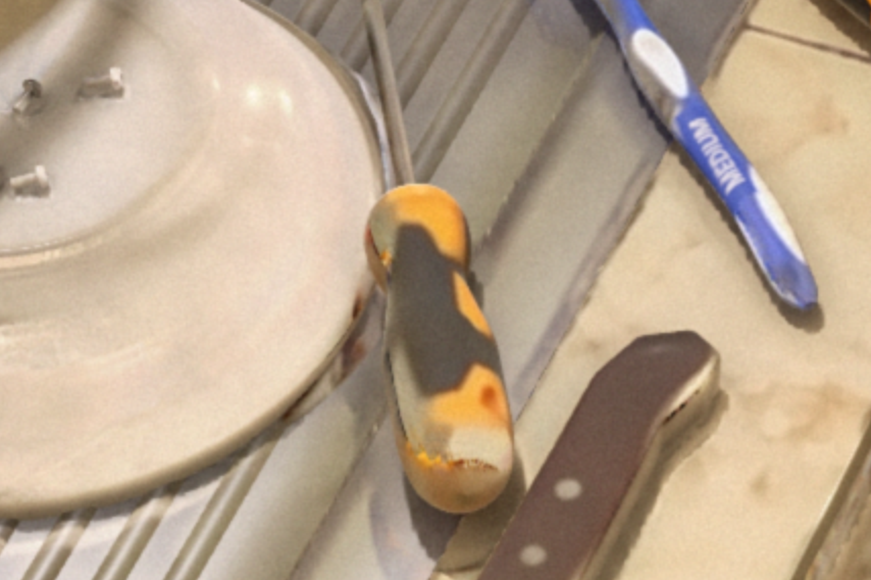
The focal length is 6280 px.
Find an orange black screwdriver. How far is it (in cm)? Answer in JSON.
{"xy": [457, 376], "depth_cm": 171.7}
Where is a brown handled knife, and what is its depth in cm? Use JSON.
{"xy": [539, 578], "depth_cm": 169.8}
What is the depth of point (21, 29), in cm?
180.5
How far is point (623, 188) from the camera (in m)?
1.809
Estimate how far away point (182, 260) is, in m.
1.750
